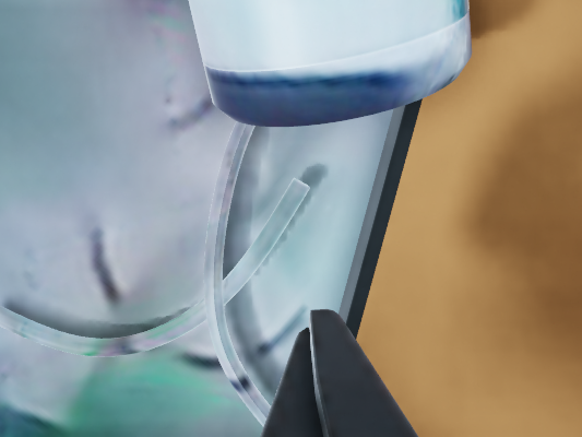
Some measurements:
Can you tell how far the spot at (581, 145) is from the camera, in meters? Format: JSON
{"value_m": 0.114}

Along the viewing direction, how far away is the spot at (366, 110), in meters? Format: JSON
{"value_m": 0.092}

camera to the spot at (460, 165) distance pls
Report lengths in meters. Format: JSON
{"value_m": 0.116}

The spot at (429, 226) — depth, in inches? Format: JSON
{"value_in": 4.6}

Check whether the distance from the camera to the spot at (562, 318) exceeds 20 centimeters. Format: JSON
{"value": false}

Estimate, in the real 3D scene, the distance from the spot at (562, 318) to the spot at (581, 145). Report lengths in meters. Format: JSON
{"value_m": 0.028}

